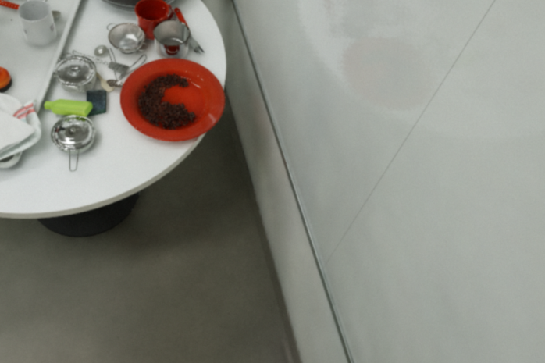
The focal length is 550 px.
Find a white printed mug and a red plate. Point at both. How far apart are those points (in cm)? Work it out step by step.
White printed mug: at (34, 9), depth ≈ 144.8 cm
Red plate: at (204, 87), depth ≈ 143.2 cm
Difference across the image ≈ 49.1 cm
Depth difference = 144.8 - 143.2 = 1.6 cm
Straight-line distance = sqrt(difference across the image^2 + depth difference^2) = sqrt(49.1^2 + 1.6^2) = 49.1 cm
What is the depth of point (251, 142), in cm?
194.4
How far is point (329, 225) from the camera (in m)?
1.275
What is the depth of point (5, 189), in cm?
121.9
